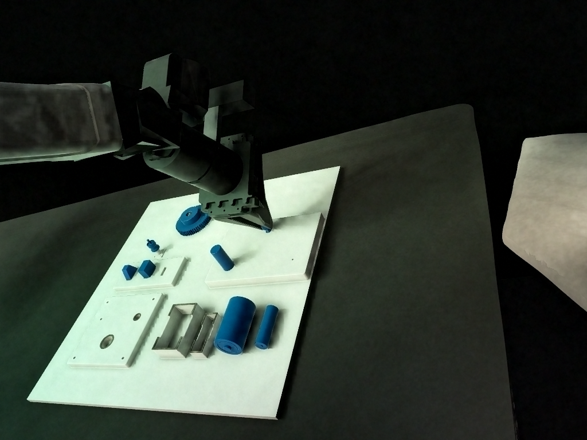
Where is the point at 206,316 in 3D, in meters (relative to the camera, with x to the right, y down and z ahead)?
(-0.108, 0.119, 0.576)

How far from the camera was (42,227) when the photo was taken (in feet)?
3.333

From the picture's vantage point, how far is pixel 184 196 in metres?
0.839

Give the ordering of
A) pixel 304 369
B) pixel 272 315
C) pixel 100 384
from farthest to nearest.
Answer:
pixel 100 384
pixel 272 315
pixel 304 369

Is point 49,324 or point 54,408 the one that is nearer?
point 54,408

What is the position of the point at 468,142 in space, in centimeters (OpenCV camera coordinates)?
(23.7, -10.6, 63.3)

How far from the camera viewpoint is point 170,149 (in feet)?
1.525

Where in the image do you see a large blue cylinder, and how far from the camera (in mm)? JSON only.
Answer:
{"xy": [231, 327], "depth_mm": 516}

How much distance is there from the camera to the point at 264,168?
0.807 meters

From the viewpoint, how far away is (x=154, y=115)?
41.9cm

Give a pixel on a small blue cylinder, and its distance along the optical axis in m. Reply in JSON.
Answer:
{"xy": [218, 252], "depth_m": 0.597}

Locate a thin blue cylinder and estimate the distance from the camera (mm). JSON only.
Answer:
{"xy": [264, 334], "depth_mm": 513}

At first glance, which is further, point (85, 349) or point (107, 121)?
point (85, 349)

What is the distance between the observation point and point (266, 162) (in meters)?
0.818

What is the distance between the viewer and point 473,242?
51.1cm

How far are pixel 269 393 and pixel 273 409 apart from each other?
19mm

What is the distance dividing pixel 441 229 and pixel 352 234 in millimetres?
113

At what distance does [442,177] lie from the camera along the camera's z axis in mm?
604

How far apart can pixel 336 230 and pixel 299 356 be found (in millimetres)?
185

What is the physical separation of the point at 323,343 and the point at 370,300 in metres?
0.070
